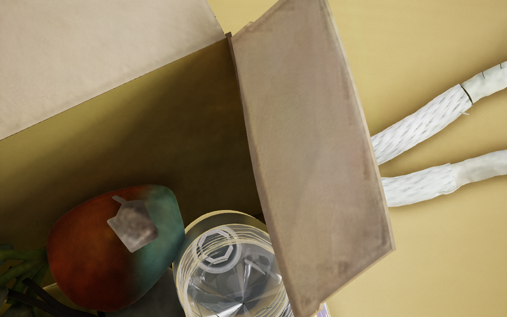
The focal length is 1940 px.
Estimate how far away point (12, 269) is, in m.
1.096
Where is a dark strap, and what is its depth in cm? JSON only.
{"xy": [55, 307], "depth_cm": 109.3}
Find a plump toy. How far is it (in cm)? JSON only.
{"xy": [104, 243], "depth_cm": 106.8}
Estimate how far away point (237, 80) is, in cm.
98.4
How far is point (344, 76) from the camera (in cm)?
92.0
